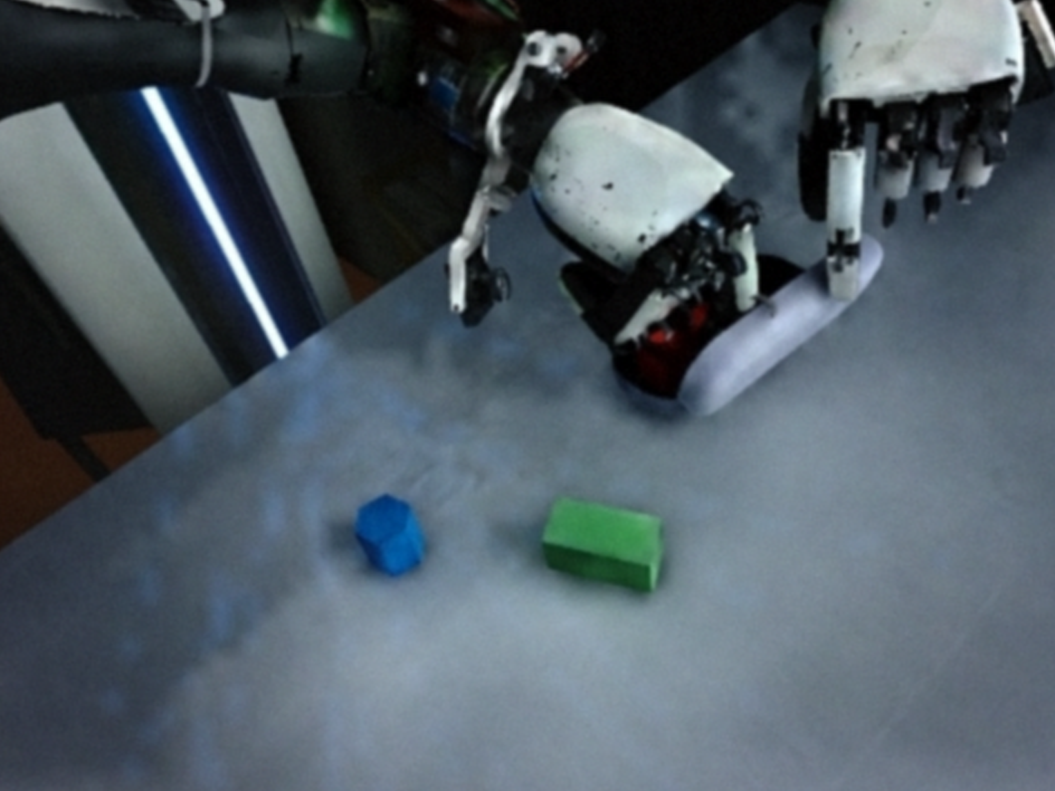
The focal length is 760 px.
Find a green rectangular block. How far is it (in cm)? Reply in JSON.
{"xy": [624, 537], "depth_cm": 39.5}
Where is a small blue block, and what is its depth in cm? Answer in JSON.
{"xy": [403, 544], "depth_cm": 41.5}
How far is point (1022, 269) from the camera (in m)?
0.536
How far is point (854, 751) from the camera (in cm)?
33.6
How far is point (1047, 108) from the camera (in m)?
0.675
